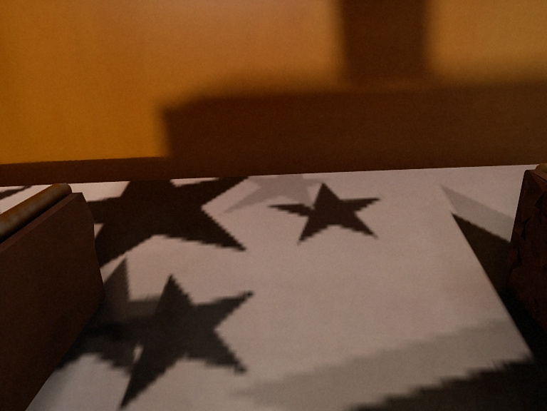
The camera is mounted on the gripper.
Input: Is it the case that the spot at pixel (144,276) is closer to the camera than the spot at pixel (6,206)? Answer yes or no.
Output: yes
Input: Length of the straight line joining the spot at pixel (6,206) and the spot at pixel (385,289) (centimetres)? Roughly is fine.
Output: 11 centimeters
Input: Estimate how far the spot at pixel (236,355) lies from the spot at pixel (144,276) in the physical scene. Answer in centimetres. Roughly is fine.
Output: 3 centimeters
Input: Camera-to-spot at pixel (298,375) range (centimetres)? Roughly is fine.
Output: 7 centimeters
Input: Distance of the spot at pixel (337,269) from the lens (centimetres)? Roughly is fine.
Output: 10 centimeters
